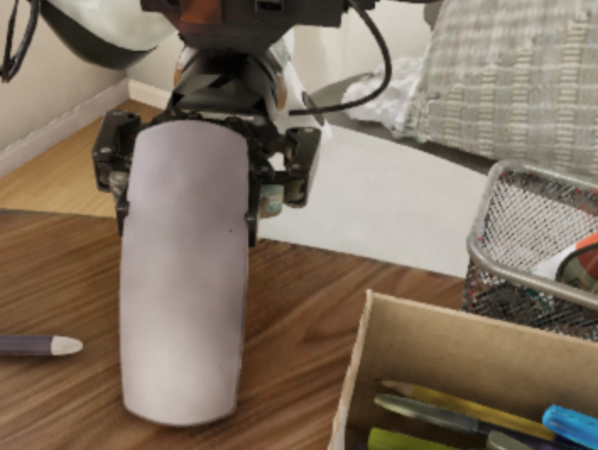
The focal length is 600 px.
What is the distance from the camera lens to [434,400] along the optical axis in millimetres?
264

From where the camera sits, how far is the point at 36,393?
13.07 inches

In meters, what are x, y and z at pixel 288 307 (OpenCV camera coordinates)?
(-0.007, 0.054, 0.394)

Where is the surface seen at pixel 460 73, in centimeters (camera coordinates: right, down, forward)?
(34.4, -31.9, 127.1)

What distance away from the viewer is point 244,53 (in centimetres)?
43.3

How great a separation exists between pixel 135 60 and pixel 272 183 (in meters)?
0.26

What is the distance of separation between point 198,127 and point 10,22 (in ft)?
0.51

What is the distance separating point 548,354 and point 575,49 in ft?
3.61

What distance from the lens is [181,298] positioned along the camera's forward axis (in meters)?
0.31

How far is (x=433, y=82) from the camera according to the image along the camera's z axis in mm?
1304

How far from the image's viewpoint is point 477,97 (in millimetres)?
1244

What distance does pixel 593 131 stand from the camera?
3.814 feet

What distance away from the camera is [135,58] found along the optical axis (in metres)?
0.53
